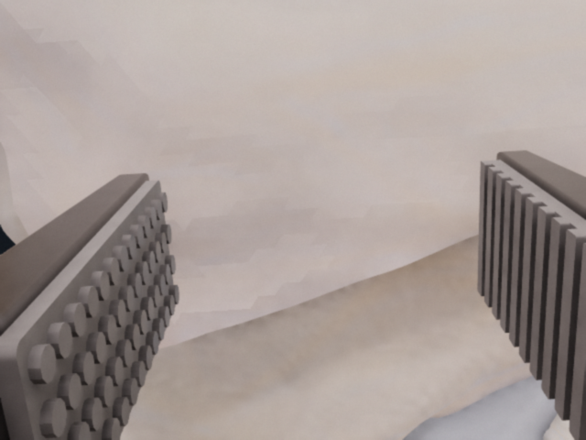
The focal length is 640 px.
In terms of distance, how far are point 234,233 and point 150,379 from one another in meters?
0.09

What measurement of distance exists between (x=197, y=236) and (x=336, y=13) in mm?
65

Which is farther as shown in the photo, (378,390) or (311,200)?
(378,390)

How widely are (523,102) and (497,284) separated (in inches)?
3.31

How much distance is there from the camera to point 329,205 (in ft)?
0.54

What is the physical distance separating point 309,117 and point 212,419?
12.0 centimetres

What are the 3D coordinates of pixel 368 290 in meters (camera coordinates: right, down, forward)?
(0.025, 0.023, 0.209)

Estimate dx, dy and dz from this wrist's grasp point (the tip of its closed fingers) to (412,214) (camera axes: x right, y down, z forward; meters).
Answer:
(0.026, -0.004, 0.062)

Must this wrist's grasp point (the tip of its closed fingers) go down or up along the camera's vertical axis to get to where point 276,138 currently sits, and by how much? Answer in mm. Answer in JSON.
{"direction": "up", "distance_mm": 22}

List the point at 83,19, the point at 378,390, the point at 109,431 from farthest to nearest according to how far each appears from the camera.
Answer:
1. the point at 378,390
2. the point at 83,19
3. the point at 109,431

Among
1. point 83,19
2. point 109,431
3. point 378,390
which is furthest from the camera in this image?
point 378,390

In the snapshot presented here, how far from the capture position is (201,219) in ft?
0.53

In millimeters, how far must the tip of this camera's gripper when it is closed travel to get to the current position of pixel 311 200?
60

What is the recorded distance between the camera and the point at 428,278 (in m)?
0.21

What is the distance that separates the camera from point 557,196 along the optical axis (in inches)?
3.01

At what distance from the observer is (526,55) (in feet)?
0.52

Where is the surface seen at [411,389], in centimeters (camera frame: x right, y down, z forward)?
(4.0, 5.7, 21.6)

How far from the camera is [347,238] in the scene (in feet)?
0.55

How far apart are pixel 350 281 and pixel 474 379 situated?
0.08 m

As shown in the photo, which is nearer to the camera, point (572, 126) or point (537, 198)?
point (537, 198)

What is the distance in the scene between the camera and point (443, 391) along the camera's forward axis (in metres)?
0.22

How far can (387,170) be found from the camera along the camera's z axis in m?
0.16

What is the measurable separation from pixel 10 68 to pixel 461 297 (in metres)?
0.15

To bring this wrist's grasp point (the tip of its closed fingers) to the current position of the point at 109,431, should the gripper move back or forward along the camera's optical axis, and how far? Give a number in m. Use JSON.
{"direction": "back", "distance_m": 0.036}

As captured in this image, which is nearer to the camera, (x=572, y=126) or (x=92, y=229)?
(x=92, y=229)

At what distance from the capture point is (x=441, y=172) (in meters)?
0.16

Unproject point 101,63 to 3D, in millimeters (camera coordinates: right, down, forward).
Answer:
(-47, -38, 155)
